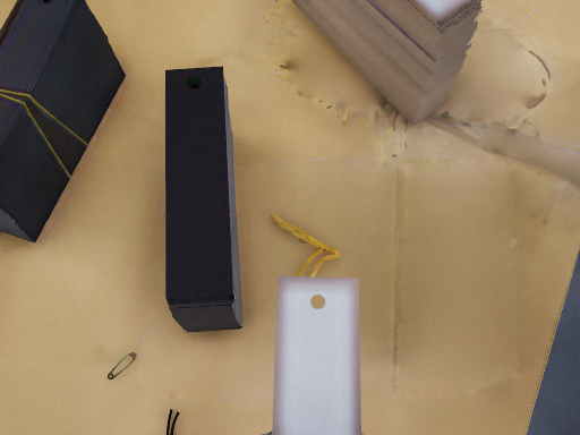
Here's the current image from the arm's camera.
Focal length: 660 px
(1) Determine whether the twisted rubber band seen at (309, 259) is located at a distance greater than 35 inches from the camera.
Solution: no
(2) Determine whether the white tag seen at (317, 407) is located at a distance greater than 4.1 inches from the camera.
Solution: yes
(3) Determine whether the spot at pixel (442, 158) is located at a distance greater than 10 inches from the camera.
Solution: yes
